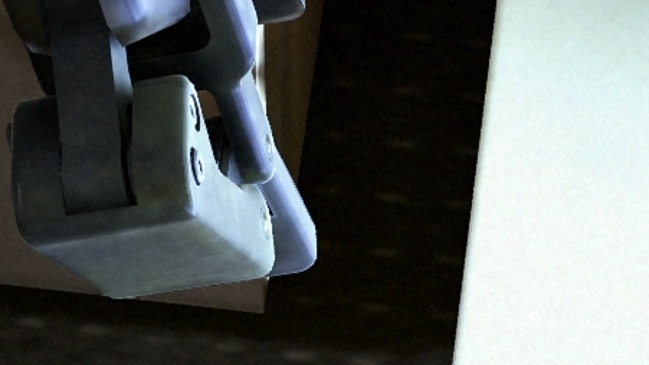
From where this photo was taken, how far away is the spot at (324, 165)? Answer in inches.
72.8 inches

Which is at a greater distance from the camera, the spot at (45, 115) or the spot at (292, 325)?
the spot at (292, 325)

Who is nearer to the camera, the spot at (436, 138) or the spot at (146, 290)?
the spot at (146, 290)

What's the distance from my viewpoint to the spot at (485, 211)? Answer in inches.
38.5 inches

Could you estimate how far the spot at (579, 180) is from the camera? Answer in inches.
38.6 inches

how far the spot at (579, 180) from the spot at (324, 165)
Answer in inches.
34.3 inches

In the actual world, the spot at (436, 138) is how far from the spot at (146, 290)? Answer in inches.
44.8 inches

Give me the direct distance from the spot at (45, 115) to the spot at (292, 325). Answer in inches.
44.8 inches

